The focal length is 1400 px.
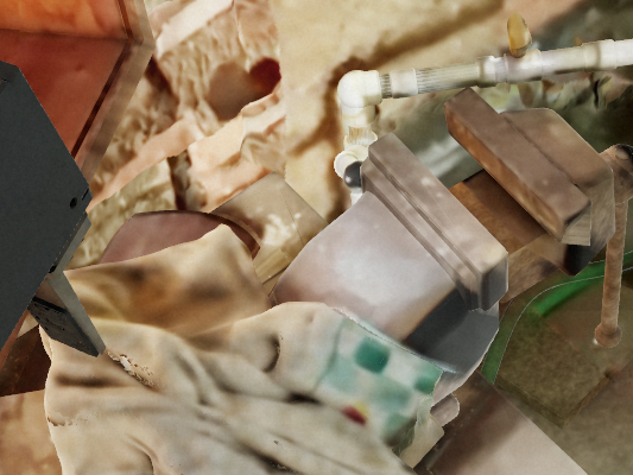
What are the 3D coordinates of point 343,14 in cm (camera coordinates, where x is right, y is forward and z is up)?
(2.6, 132.5, 21.0)

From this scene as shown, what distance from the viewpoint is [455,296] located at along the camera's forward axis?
67.3 centimetres

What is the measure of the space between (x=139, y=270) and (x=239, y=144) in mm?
579

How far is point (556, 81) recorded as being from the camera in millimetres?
1665

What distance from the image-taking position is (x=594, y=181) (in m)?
0.707

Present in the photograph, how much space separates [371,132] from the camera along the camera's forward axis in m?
1.377

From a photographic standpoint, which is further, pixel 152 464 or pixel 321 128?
pixel 321 128

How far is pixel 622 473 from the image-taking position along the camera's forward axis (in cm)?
151.9

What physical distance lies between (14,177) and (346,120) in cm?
90.9

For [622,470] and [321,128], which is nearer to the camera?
[321,128]

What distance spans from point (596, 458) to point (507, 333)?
17.4 cm

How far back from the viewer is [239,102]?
1261 mm

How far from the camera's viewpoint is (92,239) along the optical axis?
122.5 centimetres

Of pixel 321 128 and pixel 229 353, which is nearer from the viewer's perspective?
pixel 229 353

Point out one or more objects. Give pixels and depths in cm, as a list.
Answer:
- white water pipe [406,83]: 132.6 cm
- valve handle [516,35]: 130.7 cm

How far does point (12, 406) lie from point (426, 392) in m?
0.221

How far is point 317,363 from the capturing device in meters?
0.647

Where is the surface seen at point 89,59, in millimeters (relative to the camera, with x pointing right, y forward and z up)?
(-142, 878, 111)
